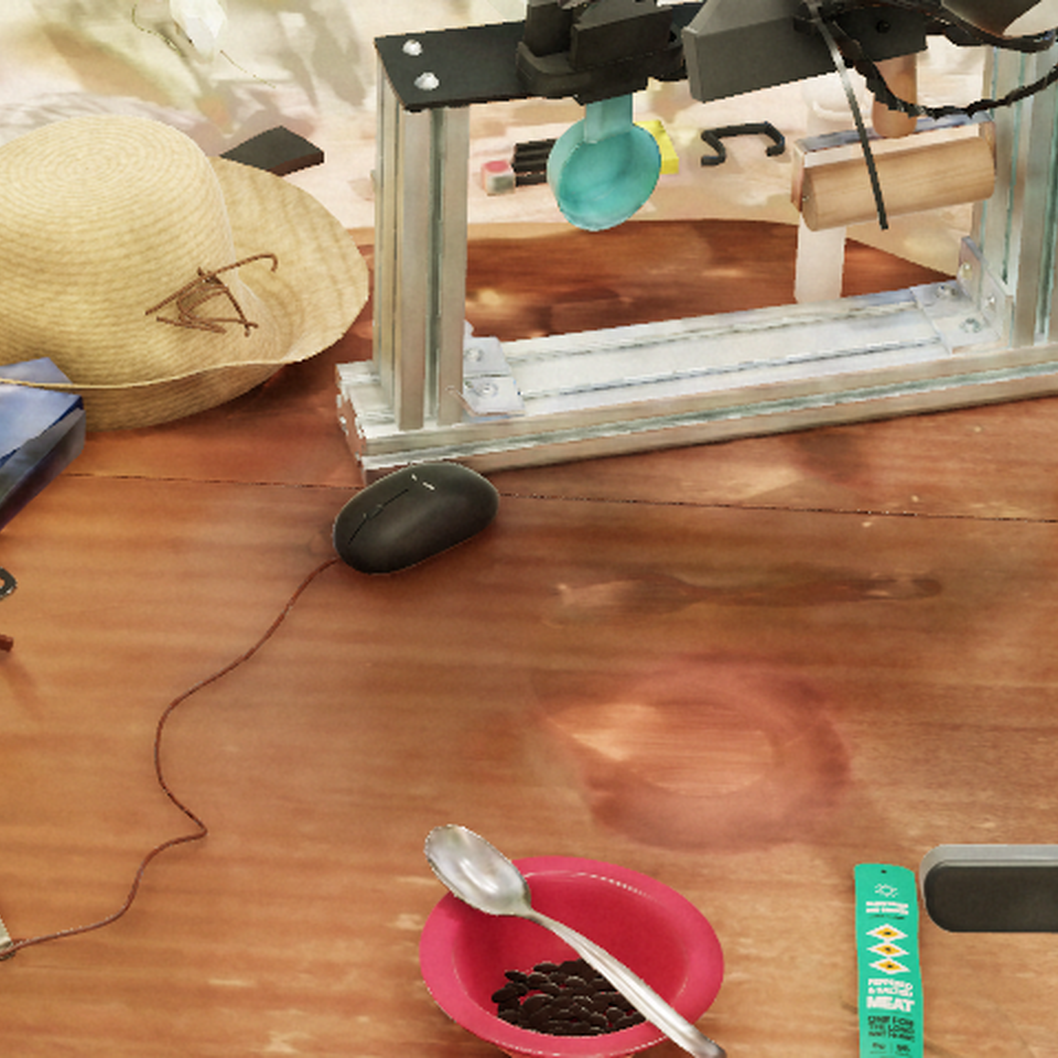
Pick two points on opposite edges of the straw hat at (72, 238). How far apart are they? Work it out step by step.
Actual span ~ 20.4 cm
Endpoints: (16, 136), (171, 420)
Span in pixels = sqrt((171 - 16)**2 + (420 - 136)**2) = 324 px
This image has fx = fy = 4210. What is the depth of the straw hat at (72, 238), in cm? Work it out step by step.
Distance = focal length * actual span / span in pixels = 4210 * 20.4 / 324 = 265.1 cm
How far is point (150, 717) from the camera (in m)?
2.35
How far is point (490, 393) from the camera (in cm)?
253.7
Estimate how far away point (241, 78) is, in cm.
292.6
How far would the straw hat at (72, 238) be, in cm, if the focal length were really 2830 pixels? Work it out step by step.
Distance = focal length * actual span / span in pixels = 2830 * 20.4 / 324 = 178.2 cm
